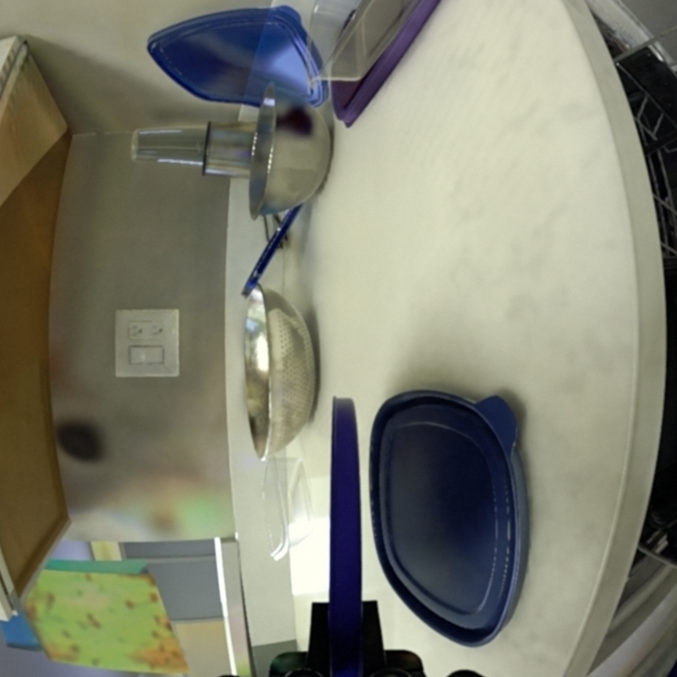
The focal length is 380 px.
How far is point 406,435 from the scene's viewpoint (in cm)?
28.2

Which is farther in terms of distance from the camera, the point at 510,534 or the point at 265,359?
the point at 265,359

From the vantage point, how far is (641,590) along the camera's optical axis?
23.4cm

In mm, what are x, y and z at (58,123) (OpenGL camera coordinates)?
(-514, 405, -488)

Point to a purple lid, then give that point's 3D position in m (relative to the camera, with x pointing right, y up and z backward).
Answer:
[398, 48], at (0.055, 0.263, -0.272)

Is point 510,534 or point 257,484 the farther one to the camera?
point 257,484

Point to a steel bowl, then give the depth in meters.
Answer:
[275,190], 0.431 meters

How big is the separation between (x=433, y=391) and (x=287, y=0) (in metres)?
0.476

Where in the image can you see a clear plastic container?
(353, 2)

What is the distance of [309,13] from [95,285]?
0.576 m

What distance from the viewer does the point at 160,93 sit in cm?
51.2

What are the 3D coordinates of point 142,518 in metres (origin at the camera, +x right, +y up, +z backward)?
(-0.389, -0.354, -0.624)

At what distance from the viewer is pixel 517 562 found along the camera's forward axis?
15.5 centimetres

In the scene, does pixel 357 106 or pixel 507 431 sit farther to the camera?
pixel 357 106

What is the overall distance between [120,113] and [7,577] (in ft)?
2.556

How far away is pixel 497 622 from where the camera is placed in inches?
6.82

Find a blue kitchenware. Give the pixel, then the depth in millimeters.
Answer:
(476,583), 192 millimeters

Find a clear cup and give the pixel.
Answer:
(180, 145)

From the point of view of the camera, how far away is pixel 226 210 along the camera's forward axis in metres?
0.693

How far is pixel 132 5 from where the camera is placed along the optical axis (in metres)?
0.299

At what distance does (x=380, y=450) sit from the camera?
32.7cm

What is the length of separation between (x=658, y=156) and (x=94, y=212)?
0.920 m
